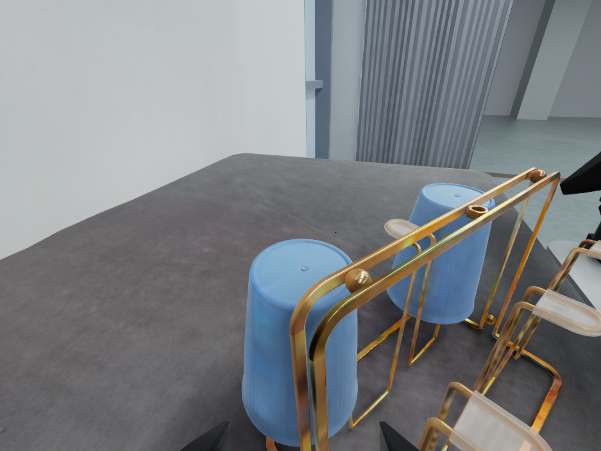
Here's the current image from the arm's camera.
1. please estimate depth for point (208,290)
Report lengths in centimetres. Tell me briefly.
35 cm or so.
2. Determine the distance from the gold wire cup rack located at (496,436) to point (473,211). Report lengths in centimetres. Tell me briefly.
Best guess: 10 cm.
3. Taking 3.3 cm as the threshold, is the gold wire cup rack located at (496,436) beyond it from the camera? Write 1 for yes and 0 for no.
1
